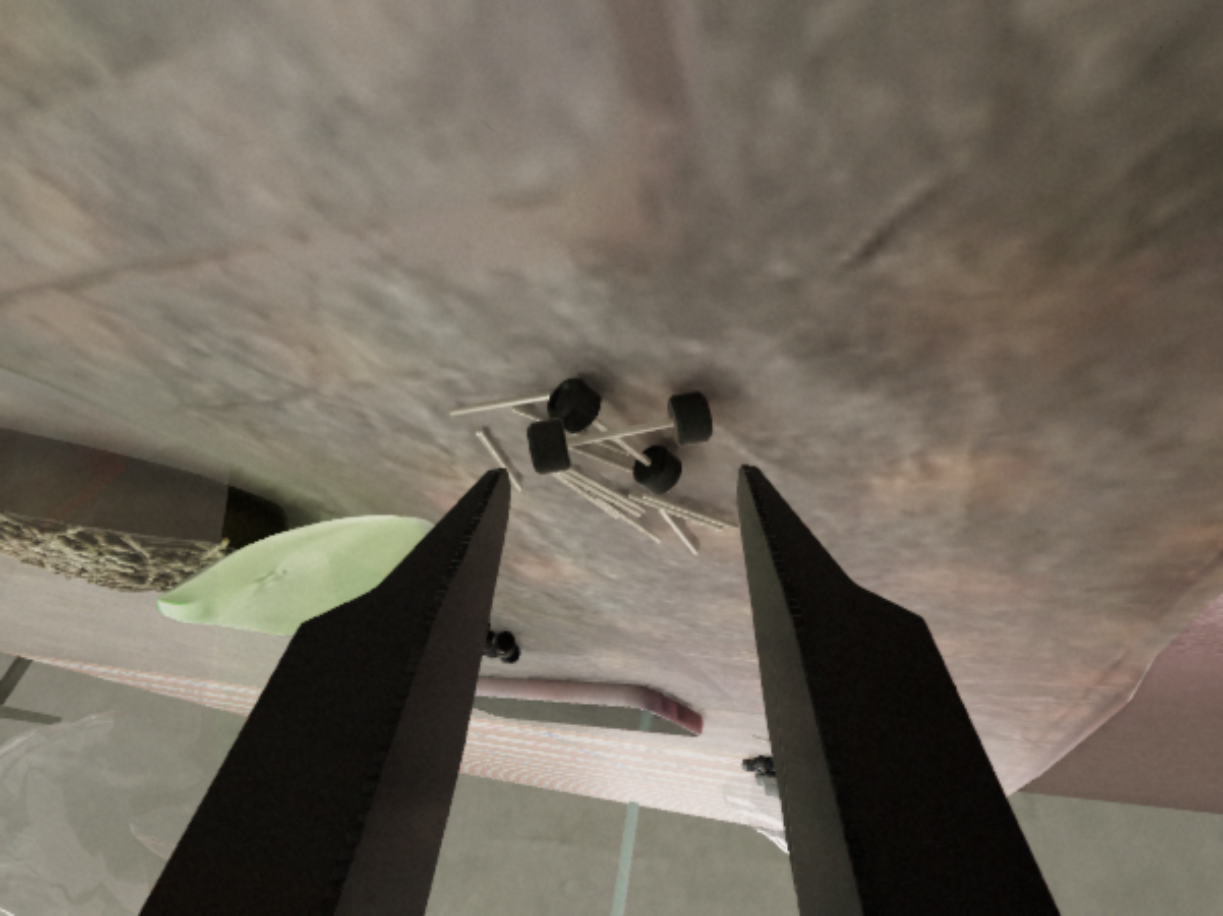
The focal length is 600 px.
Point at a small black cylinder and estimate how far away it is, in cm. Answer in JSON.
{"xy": [686, 426], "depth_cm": 9.6}
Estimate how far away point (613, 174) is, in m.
0.07
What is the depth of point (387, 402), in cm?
12.3
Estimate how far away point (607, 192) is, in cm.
7.3
